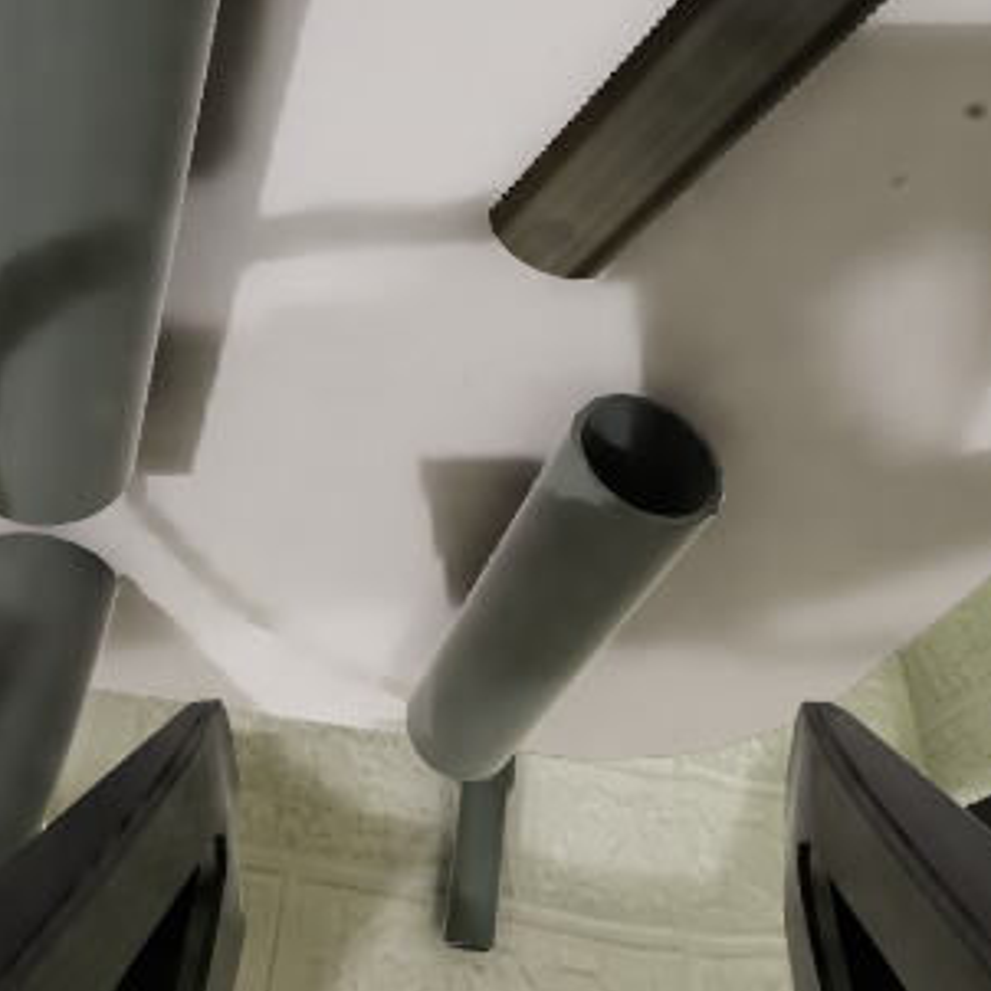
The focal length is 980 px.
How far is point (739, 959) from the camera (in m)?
0.474
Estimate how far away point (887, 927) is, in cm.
6.9
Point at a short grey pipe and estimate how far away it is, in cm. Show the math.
Pixel: (648, 490)
Edge pixels: (498, 543), (610, 636)
Size in the image = sqrt((610 - 498)**2 + (636 - 543)**2) = 146 px
Physical size ~ 2.5 cm
Depth = focal length * physical size / size in the image = 980 * 2.5 / 146 = 16.8 cm
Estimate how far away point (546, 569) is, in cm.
16.0
